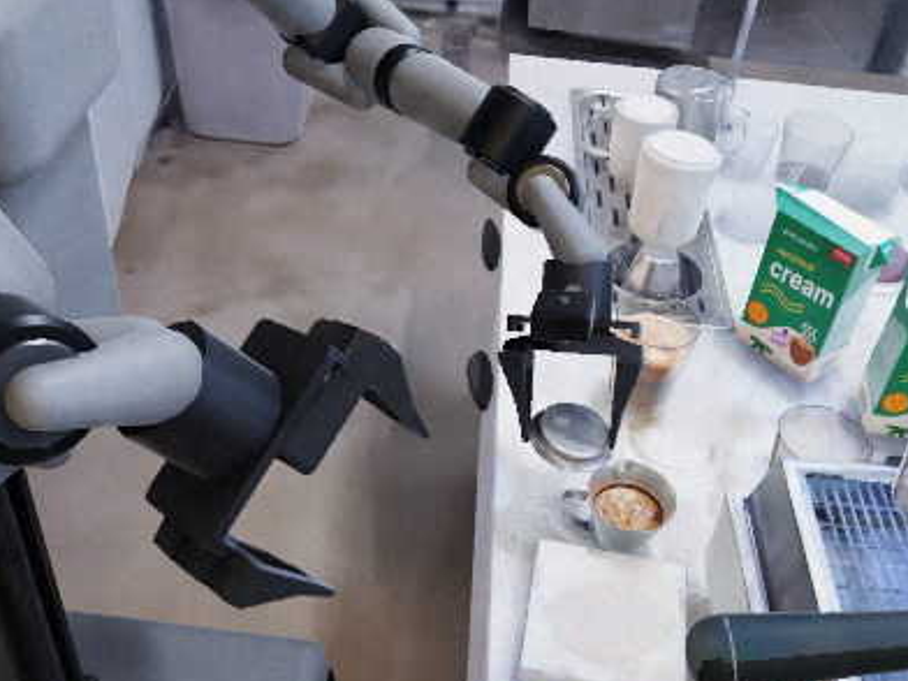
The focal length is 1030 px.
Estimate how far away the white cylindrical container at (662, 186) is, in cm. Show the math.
True span ≈ 8.5 cm
Edges: (635, 182), (709, 194)
Apparent span = √((709 − 635)² + (194 − 182)²) = 75 px
Distance = focal length × true span / apparent span = 1030 × 8.5 / 75 = 116.7 cm
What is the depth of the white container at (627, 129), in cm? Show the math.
True span ≈ 9.5 cm
Edges: (606, 157), (653, 95)
Apparent span = √((653 − 606)² + (157 − 95)²) = 78 px
Distance = focal length × true span / apparent span = 1030 × 9.5 / 78 = 125.4 cm
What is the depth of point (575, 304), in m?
0.72
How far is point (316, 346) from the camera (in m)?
0.46
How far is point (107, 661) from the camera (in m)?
1.45
